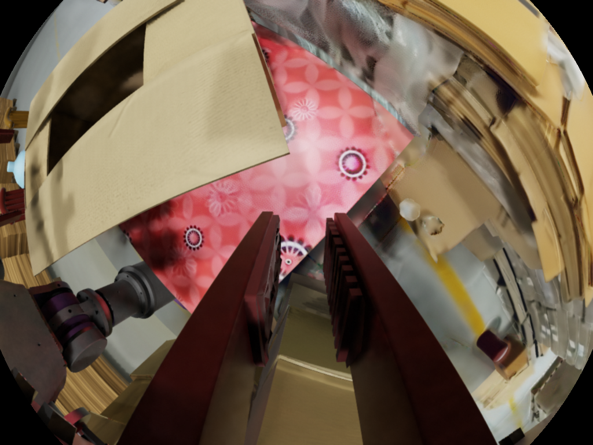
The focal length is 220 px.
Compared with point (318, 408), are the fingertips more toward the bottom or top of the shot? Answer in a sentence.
The fingertips are nearer the top of the shot than point (318, 408).
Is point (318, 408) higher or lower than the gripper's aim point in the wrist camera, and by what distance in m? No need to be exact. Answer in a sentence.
Seen from the wrist camera, point (318, 408) sits off the gripper axis vertically, at 0.42 meters down.
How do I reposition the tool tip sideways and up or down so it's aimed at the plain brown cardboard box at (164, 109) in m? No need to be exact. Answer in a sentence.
Centering the claw on the plain brown cardboard box at (164, 109) means moving it 0.11 meters to the left and 0.07 meters up.
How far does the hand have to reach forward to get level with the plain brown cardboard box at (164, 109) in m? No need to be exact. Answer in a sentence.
To be level with the plain brown cardboard box at (164, 109), the gripper must still advance 0.10 meters.
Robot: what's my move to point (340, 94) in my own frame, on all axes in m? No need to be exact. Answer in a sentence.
The move that takes the tool tip to point (340, 94), in its own frame, is 0.08 meters to the right, 0.14 meters up and 0.38 meters forward.
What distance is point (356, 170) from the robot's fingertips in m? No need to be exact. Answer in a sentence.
Measured from the fingertips, point (356, 170) is 0.35 meters away.
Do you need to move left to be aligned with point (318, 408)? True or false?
false
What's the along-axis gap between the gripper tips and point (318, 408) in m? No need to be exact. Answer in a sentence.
Along the gripper's pointing direction, point (318, 408) lies ahead of the fingertips by 0.11 meters.
